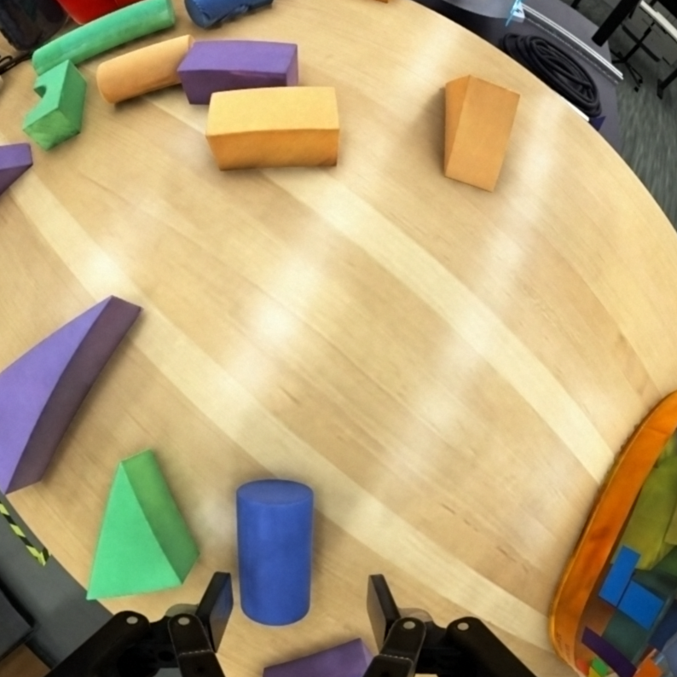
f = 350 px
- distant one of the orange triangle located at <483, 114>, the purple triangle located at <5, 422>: orange triangle
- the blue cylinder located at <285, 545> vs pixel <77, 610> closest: blue cylinder located at <285, 545>
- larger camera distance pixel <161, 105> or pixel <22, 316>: pixel <161, 105>
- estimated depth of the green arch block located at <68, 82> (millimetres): 165
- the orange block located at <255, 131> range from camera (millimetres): 162
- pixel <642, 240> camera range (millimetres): 228
